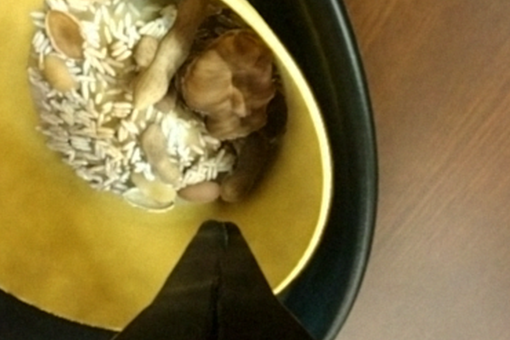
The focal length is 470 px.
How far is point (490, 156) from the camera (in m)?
0.16
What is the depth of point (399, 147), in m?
0.16
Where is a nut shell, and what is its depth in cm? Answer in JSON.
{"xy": [70, 40], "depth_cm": 14.4}
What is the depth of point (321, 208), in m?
0.11
